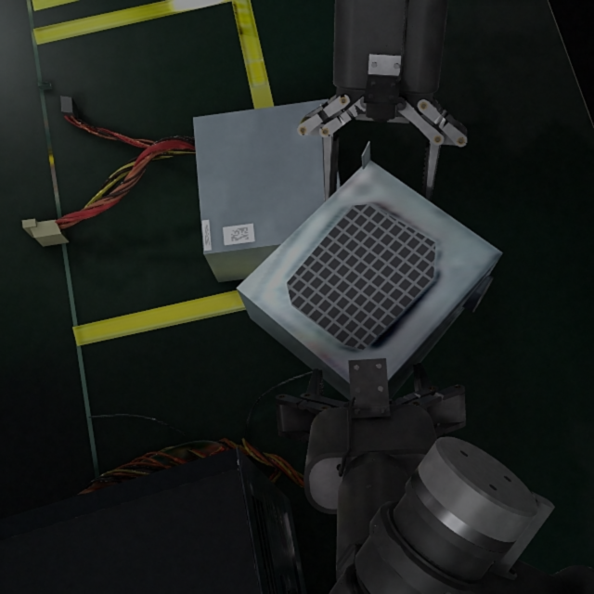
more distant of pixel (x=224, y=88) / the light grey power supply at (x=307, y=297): pixel (x=224, y=88)
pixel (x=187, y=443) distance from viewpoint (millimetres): 899
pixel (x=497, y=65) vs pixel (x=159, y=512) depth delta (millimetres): 470
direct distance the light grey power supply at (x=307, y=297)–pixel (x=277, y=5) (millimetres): 468
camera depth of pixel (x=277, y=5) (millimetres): 1066
